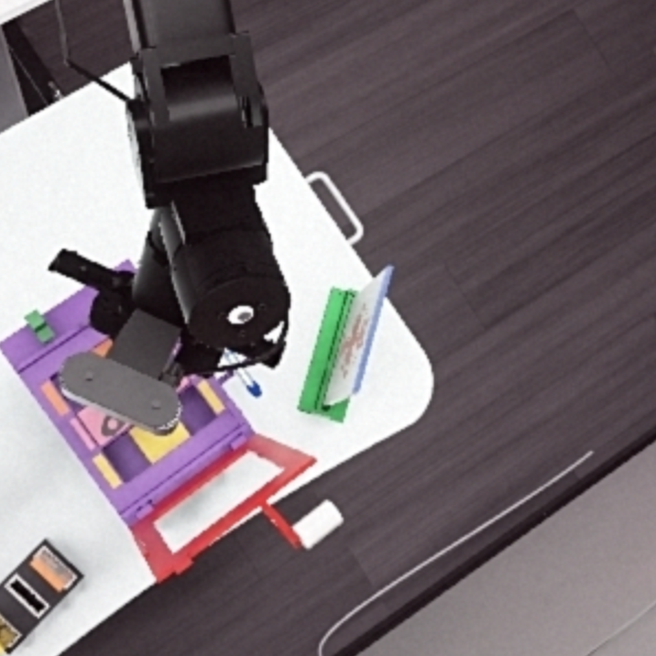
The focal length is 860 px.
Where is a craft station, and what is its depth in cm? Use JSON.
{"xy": [119, 467], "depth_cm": 73.5}
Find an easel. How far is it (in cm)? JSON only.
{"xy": [337, 414], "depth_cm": 86.4}
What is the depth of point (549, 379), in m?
1.63
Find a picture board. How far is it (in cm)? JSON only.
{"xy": [351, 384], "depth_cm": 75.1}
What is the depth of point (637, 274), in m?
1.69
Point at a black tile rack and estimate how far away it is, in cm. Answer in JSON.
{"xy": [25, 602], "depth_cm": 76.7}
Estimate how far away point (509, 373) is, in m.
1.62
